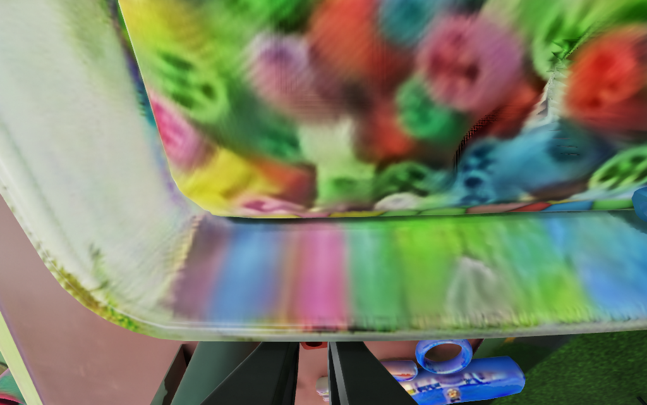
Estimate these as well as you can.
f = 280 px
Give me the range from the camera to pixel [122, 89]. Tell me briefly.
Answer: Pixel [122, 89] sits 6.0 centimeters from the camera.
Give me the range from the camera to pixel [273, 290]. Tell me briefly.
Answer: Pixel [273, 290] sits 6.4 centimeters from the camera.
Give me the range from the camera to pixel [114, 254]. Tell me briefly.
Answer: Pixel [114, 254] sits 5.8 centimeters from the camera.
